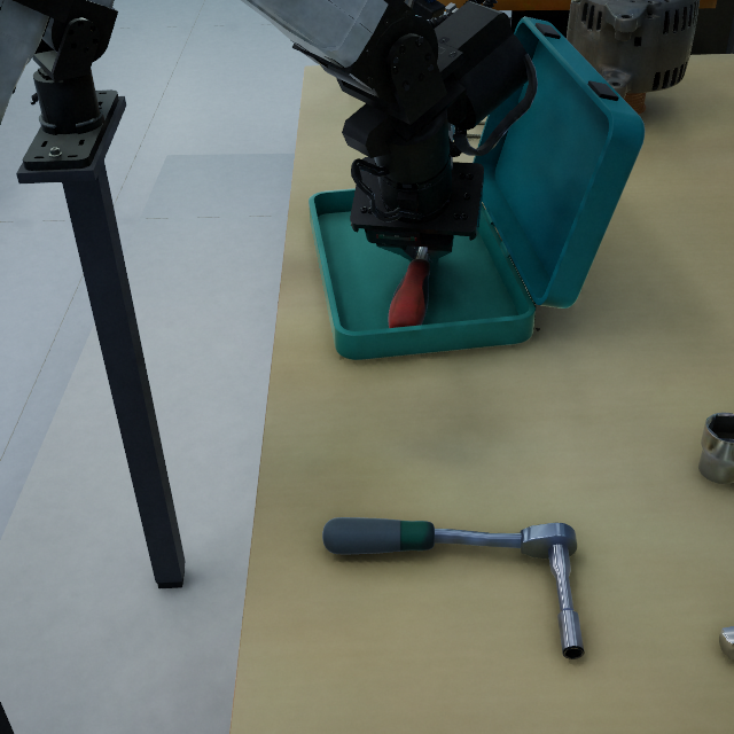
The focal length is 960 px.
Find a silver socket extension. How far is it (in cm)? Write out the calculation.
Pixel: (569, 631)
Endpoints: (556, 544), (574, 659)
Size in pixels = sqrt((574 - 556)^2 + (659 - 544)^2) = 116 px
Physical size ≈ 7.0 cm
Depth = focal length * physical size / size in pixels = 960 * 7.0 / 116 = 57.9 cm
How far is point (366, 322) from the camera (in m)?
0.794
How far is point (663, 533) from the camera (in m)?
0.606
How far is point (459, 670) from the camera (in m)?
0.529
